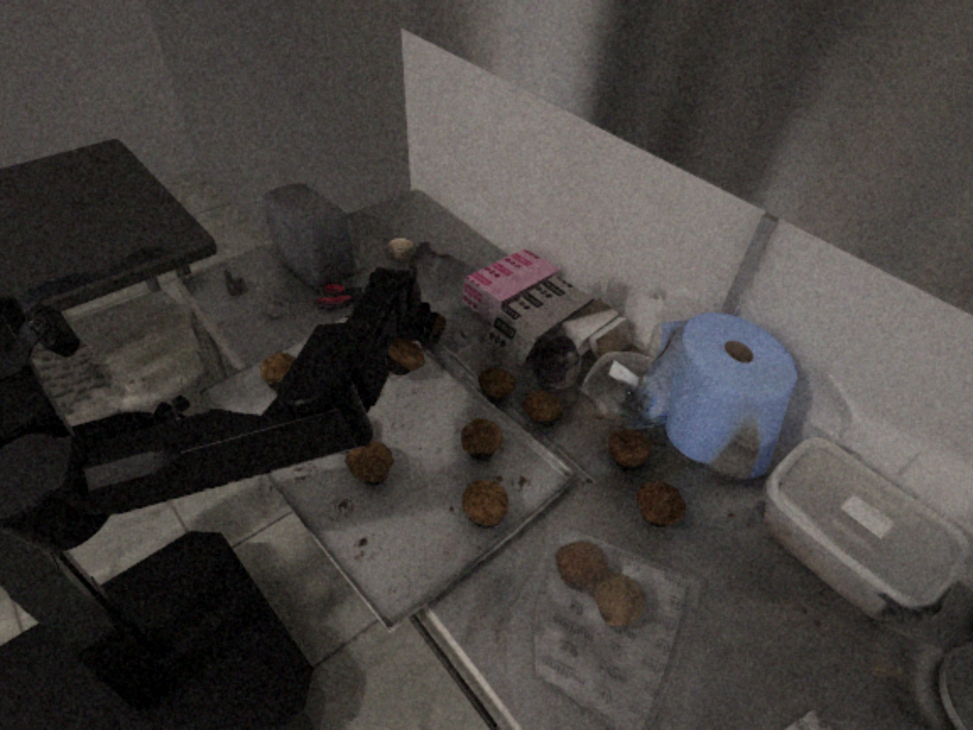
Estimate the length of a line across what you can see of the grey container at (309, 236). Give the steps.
Actual size ≈ 24.8 cm
Edge pixels: (296, 182), (321, 286)
Size in the image = sqrt((321 - 296)^2 + (286 - 182)^2) = 107 px
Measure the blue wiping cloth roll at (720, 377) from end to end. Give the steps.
Actual size ≈ 27.0 cm
Edge pixels: (692, 462), (740, 317)
Size in the image = sqrt((740 - 692)^2 + (462 - 317)^2) = 153 px
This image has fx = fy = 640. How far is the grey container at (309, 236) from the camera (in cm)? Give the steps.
Depth = focal length * actual size / size in the image = 640 * 24.8 / 107 = 148.3 cm
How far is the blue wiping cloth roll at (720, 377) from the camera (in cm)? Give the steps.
Depth = focal length * actual size / size in the image = 640 * 27.0 / 153 = 112.9 cm
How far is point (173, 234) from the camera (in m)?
1.62
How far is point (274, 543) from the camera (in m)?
2.02
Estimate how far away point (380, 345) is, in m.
0.93
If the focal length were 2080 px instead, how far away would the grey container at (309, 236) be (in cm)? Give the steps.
Depth = focal length * actual size / size in the image = 2080 * 24.8 / 107 = 482.1 cm
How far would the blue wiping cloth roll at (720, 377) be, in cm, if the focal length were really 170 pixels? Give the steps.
Depth = focal length * actual size / size in the image = 170 * 27.0 / 153 = 30.0 cm
